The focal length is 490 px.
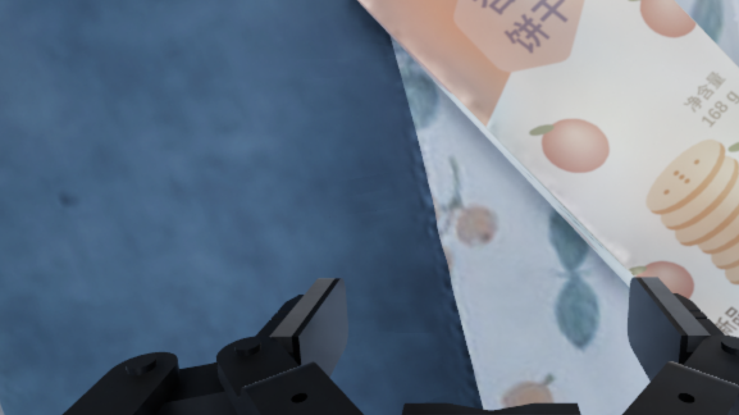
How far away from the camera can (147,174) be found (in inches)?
11.45

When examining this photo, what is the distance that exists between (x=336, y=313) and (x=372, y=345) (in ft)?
0.45

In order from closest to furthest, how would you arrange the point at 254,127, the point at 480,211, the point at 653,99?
the point at 653,99
the point at 480,211
the point at 254,127

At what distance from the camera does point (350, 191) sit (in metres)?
0.27

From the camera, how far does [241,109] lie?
0.897 ft

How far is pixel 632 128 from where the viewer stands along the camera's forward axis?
0.17 meters

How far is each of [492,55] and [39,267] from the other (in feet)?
0.89

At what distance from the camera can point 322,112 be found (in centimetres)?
26.3

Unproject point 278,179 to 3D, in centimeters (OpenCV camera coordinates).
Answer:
(-4.4, -1.5, 27.3)

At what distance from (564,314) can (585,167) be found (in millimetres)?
96

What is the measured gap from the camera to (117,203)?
0.975 feet

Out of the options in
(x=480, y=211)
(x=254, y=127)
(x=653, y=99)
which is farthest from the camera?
(x=254, y=127)

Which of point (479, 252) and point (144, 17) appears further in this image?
point (144, 17)

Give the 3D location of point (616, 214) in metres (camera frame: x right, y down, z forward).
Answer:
(0.100, 0.003, 0.180)

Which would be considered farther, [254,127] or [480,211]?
[254,127]

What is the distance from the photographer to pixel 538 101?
0.601 ft

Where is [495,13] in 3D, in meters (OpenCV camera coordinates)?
(0.050, -0.076, 0.184)

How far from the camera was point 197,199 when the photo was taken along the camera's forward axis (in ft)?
0.94

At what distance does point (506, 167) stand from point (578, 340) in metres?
0.10

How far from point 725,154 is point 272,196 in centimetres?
21.7

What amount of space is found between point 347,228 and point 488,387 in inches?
4.47

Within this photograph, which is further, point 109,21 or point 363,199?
point 109,21

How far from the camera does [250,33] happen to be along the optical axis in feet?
0.88
